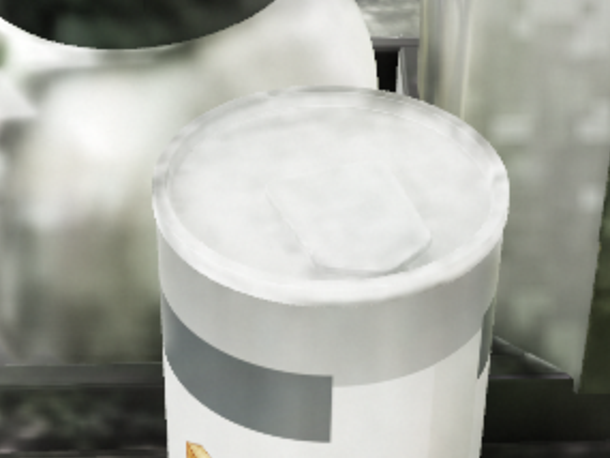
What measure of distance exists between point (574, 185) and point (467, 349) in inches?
4.87

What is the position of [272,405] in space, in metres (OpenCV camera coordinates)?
(-0.007, 0.037, 0.337)

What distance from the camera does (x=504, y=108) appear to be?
45.8cm

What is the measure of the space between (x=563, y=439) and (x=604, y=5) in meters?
0.16

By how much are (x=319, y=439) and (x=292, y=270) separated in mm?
40

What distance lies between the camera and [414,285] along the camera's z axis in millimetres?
319

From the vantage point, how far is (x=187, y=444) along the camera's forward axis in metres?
0.36

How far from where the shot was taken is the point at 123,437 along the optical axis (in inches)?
19.77

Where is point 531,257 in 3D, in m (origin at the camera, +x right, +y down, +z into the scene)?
(0.069, 0.009, 0.480)

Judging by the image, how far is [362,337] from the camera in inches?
12.75

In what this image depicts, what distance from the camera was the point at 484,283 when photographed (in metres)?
0.34

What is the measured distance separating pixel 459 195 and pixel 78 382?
0.602 ft

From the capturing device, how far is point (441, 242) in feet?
1.10

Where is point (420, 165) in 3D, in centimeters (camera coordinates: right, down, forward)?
(2.6, -1.4, 35.7)

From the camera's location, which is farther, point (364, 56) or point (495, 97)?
point (364, 56)

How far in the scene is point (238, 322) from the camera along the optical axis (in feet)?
1.07

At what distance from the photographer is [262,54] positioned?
48.6 centimetres

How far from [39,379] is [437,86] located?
0.17 metres
